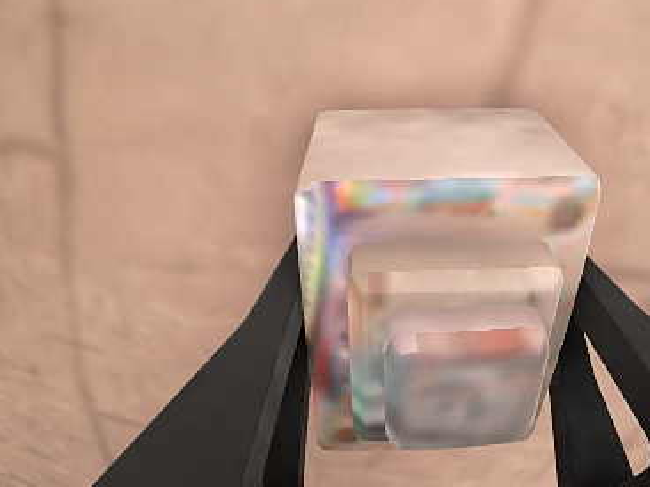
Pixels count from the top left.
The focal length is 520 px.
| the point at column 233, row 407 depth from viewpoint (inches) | 3 |
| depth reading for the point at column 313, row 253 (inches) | 4 |
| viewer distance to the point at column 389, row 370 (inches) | 3 |
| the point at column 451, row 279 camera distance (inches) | 3 |
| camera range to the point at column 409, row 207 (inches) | 3 |
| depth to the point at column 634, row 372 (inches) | 3 |
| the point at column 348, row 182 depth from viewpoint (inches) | 3 |
